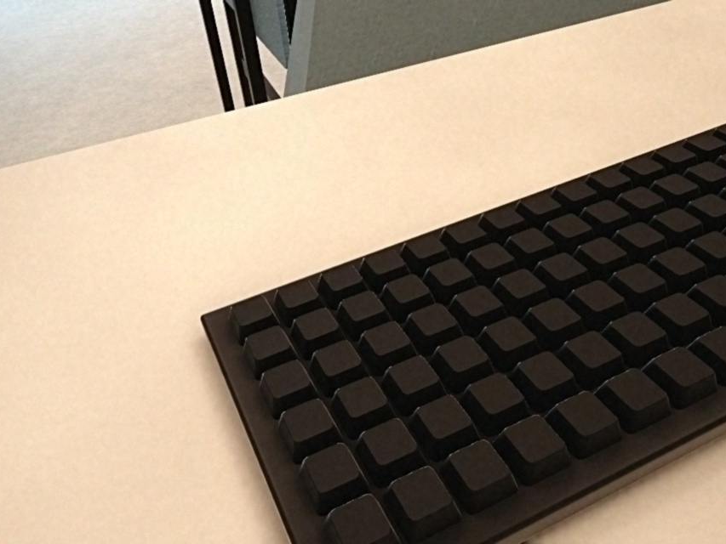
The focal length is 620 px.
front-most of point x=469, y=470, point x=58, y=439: point x=469, y=470
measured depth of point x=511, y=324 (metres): 0.22
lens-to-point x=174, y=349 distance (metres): 0.25
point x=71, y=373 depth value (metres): 0.24
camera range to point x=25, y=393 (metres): 0.24
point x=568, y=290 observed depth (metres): 0.24
